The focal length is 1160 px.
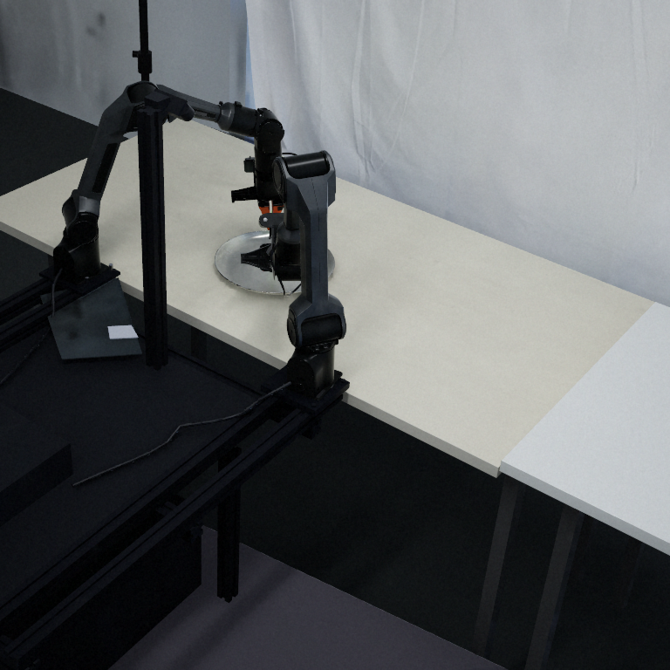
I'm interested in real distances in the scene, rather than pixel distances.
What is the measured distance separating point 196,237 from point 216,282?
0.630ft

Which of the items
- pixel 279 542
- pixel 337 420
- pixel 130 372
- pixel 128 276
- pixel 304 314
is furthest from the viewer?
pixel 337 420

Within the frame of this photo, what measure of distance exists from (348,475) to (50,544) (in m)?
1.38

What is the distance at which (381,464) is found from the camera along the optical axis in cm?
316.8

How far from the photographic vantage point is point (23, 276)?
3.82 meters

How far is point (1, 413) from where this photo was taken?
1986mm

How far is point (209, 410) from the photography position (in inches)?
84.24

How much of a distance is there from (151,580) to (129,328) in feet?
1.62

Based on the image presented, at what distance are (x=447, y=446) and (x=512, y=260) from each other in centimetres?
68.3

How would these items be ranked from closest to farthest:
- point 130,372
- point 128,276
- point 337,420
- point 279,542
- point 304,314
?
point 304,314 → point 130,372 → point 128,276 → point 279,542 → point 337,420

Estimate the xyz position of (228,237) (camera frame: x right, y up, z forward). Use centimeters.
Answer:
(-24.2, 22.1, 263.6)

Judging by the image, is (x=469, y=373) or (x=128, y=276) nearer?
(x=469, y=373)

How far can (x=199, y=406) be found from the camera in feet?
7.04

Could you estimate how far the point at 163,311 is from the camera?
2170 mm

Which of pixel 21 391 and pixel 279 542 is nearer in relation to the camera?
pixel 21 391

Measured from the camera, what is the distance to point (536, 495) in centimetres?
310.6

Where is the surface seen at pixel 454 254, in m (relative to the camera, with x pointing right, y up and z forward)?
(0.271, 0.183, 2.639)

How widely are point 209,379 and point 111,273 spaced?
38.6 centimetres

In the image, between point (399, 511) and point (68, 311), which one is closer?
point (68, 311)

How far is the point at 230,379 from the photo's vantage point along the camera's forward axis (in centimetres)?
223.2

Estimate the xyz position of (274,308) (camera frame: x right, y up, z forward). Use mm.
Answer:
(-126, 55, 2411)

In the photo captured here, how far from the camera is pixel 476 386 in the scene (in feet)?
7.33

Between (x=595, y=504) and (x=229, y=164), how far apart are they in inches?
55.19
